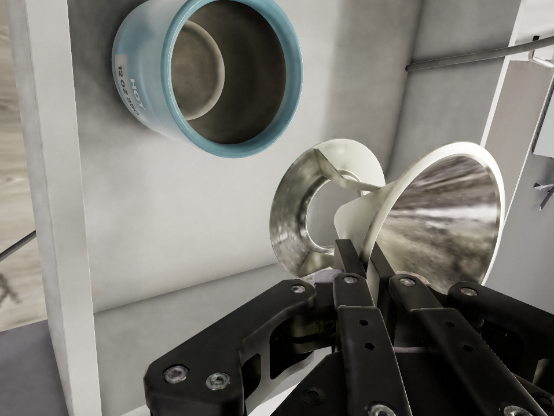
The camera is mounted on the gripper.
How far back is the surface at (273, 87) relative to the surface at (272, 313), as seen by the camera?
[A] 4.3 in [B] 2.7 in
[A] 4.3 in

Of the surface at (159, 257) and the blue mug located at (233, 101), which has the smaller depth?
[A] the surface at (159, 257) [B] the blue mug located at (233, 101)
[B] the blue mug located at (233, 101)

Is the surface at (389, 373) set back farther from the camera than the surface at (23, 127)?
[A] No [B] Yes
[A] No

